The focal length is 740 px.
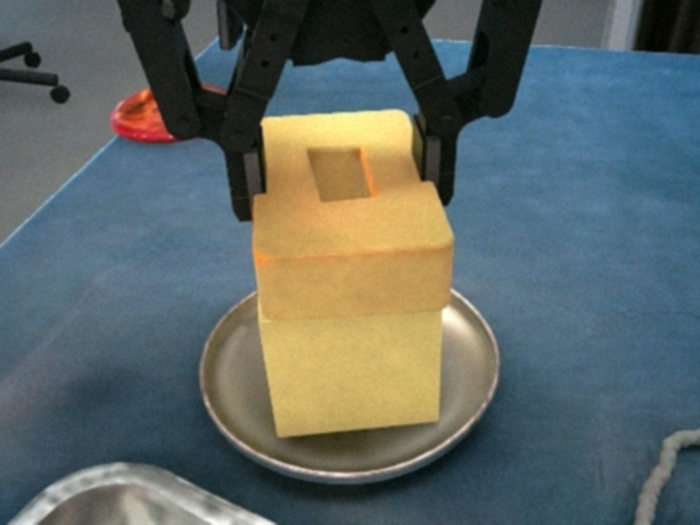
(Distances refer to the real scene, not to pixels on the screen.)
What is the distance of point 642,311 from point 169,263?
10.14 inches

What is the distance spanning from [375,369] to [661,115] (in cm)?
36.8

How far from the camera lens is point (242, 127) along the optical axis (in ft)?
0.838

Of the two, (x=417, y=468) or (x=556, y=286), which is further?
(x=556, y=286)

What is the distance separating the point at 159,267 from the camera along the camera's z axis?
42.3cm

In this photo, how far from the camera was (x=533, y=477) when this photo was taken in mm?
301

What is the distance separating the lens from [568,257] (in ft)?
1.369

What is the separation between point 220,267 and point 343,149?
0.148 metres

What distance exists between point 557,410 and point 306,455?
112 millimetres

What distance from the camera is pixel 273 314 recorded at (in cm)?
25.9

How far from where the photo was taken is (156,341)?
0.373 metres

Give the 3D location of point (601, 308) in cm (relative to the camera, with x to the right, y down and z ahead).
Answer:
(12.9, 2.4, 38.2)

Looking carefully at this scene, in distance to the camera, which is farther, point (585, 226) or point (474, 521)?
point (585, 226)

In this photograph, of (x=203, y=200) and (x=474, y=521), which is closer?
(x=474, y=521)

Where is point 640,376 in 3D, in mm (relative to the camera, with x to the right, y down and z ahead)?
(134, 53, 343)

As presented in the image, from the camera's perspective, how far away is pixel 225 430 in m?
0.306

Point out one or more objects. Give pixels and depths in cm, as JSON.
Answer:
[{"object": "pale yellow block", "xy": [388, 248], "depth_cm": 24.5}, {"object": "rope", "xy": [648, 511], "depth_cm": 27.6}]

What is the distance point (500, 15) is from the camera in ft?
0.794
